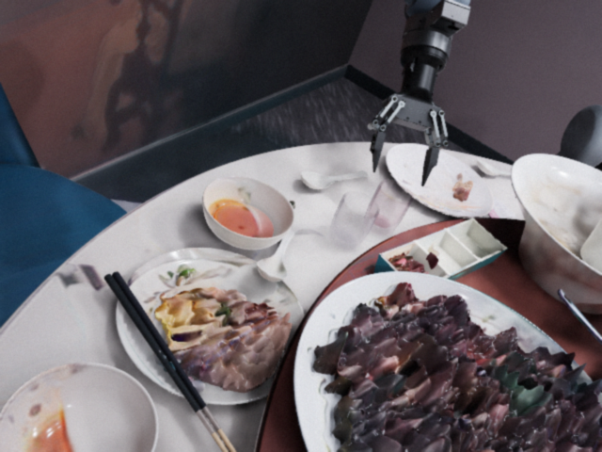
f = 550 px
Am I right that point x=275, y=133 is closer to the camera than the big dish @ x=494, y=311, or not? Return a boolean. False
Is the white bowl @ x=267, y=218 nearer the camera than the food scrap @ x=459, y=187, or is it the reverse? The white bowl
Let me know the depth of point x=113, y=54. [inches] 62.1 inches
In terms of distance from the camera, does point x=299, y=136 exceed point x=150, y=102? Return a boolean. True
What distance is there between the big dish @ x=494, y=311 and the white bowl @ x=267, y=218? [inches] 12.2 inches
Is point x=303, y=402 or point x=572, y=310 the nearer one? Point x=303, y=402
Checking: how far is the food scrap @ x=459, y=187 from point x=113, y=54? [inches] 43.1 inches
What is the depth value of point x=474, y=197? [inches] 39.5 inches
